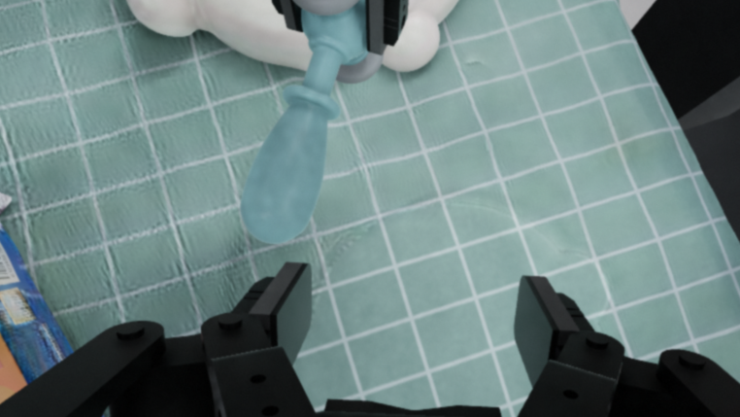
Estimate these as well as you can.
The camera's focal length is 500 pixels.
Are the gripper and the surface at <325, 64> aligned to within 4 cm? No
Find the gripper displacement, left-right and up-down in the camera view, that aligns it with the blue toy hammer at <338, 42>. Centering the claw on the blue toy hammer means moving it 3.5 cm left and 7.9 cm up.
Operator question: how far should I jog the arm left/right and up/down to center on the surface at <219, 47>? The planar move that aligns the end effector with the surface at <219, 47> is 14.7 cm left and 8.4 cm up.
fingertips to the blue toy hammer, forward component along the gripper's pointing direction only? Only counting the approach direction, the blue toy hammer is forward of the fingertip plane by 9.9 cm.
Does the TCP fall short of the surface at <219, 47> after 10 cm along its heading? Yes
